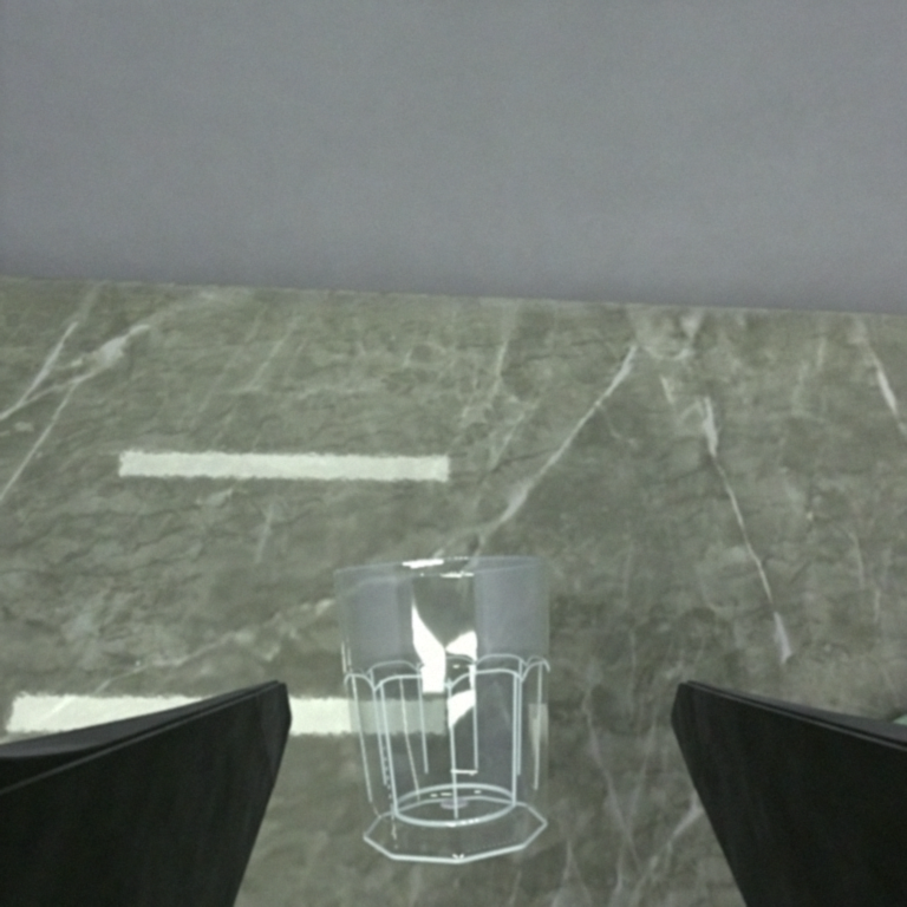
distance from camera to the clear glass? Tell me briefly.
Somewhere near 194mm.
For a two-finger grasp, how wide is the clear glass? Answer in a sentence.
It's about 69mm across.
